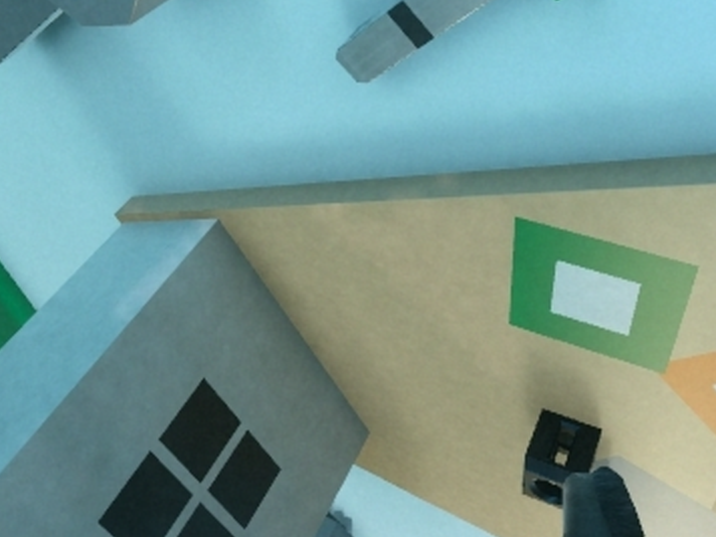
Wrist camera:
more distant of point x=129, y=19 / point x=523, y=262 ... point x=523, y=262
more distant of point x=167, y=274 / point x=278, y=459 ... point x=278, y=459
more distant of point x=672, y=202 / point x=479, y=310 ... point x=479, y=310
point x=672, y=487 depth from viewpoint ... 9.9 inches
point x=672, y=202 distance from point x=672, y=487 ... 4.9 inches
